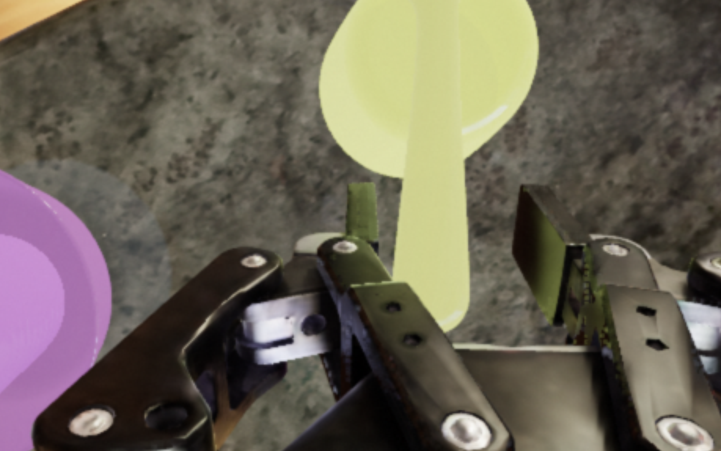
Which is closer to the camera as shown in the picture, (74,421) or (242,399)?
(74,421)

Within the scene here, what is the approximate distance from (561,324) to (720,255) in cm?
3.5

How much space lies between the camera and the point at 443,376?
0.083 metres

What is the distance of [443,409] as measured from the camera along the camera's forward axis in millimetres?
77

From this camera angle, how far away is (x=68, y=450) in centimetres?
7.4

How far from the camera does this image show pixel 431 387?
8.1 cm

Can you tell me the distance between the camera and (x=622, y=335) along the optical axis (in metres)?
0.093

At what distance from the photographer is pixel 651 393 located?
0.267ft

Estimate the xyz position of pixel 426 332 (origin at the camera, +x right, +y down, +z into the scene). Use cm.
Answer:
(1.0, 1.6, 9.2)

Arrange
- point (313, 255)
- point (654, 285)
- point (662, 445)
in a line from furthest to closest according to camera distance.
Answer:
point (313, 255) → point (654, 285) → point (662, 445)

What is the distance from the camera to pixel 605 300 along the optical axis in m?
0.102

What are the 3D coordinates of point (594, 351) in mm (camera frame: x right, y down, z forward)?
(38, 20, 102)

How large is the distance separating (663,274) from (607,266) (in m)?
0.018

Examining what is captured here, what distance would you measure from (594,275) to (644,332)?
0.024 m

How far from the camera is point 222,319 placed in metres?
0.104

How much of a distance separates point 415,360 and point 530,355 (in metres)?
0.023

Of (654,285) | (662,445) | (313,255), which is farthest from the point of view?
(313,255)

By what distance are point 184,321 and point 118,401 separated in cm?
2.0

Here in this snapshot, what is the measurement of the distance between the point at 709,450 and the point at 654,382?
0.012 metres

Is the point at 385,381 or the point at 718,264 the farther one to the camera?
the point at 718,264

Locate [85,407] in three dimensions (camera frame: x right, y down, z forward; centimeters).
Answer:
(-3.7, 2.5, 8.1)

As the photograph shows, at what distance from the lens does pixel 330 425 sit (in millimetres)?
83

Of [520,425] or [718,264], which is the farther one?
[718,264]
